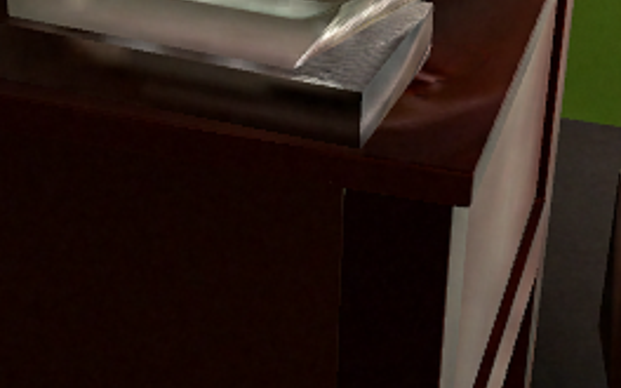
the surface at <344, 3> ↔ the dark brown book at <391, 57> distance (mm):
44
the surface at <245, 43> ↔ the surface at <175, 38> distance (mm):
32
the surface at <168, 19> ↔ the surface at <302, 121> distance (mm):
71
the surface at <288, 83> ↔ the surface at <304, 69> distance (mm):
11
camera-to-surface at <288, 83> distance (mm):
607
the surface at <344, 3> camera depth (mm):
594
